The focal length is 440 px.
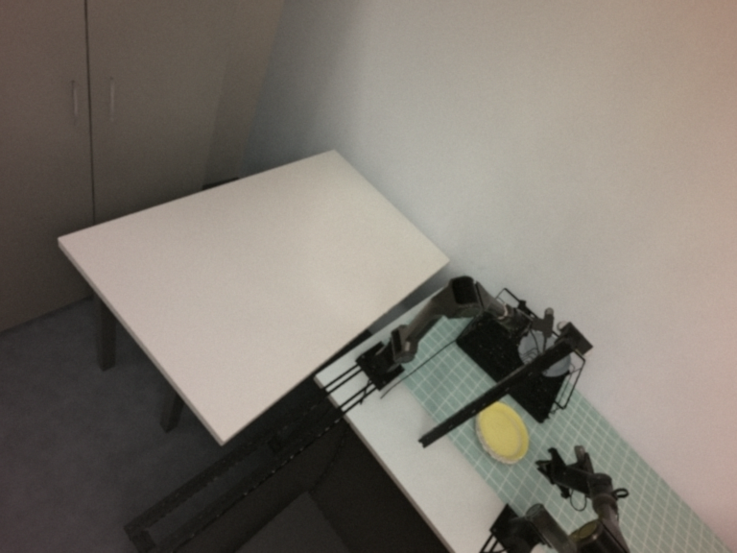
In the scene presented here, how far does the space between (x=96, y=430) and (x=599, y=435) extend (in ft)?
6.174

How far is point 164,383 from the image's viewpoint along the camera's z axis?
1866 millimetres

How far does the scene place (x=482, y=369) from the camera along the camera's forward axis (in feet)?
5.304

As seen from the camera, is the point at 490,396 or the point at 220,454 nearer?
the point at 490,396

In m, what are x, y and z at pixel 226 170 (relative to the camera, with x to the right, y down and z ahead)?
(-0.850, -0.637, 2.672)

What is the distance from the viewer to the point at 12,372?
5.463 ft

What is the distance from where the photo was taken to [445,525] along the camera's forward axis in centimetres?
121.6

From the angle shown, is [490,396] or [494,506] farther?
[494,506]

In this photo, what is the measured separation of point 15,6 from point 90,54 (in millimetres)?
195

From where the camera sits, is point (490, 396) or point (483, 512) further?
point (483, 512)

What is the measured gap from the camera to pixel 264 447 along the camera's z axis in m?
1.876

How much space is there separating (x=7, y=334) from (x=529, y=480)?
199.2 centimetres

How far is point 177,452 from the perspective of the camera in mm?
1731

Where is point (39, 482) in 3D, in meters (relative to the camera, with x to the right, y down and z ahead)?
(-1.114, 0.698, 1.507)

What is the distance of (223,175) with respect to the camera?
8.799 feet

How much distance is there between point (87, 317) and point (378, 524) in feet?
4.936

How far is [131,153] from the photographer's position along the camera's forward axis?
150.3 cm
